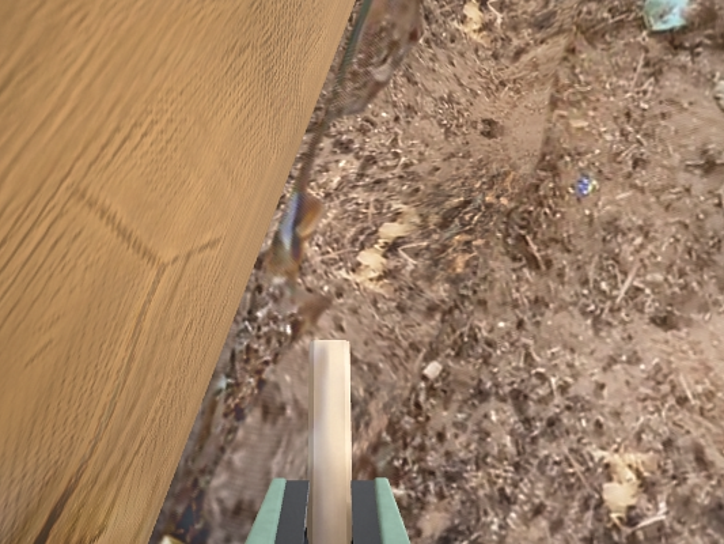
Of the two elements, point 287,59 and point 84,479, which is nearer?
point 84,479

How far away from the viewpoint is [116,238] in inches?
12.80

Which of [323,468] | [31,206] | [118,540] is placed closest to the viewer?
[323,468]

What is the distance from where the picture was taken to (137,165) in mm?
328

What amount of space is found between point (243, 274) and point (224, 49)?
238 mm

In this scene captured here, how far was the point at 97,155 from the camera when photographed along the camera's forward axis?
28.7 cm

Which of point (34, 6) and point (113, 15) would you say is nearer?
point (34, 6)

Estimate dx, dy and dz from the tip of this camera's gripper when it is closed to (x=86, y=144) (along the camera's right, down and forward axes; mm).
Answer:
(-121, -140, 84)

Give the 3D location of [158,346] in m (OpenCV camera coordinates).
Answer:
(-0.148, 0.053, 0.421)

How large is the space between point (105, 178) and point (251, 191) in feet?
0.79

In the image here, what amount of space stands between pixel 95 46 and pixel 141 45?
4.0 cm

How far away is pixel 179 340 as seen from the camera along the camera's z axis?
0.46 metres

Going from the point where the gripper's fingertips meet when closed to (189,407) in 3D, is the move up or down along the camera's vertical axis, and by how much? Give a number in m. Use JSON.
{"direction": "down", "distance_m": 0.042}

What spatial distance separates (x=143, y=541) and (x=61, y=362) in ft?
0.88

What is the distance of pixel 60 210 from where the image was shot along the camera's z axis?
27.0 cm

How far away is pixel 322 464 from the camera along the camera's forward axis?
199 mm

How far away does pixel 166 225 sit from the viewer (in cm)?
38.3

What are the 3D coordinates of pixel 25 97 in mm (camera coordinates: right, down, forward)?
(-134, -69, 229)

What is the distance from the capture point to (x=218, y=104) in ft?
1.36

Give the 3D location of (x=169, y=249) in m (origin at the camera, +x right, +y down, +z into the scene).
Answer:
(-0.132, -0.015, 0.397)

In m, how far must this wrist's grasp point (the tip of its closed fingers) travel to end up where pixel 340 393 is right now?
0.04

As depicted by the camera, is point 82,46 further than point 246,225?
No

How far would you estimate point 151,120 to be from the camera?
1.082ft

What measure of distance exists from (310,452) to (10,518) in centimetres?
19.7

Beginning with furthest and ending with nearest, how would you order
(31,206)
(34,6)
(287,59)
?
1. (287,59)
2. (31,206)
3. (34,6)

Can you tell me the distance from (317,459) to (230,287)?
0.37 meters
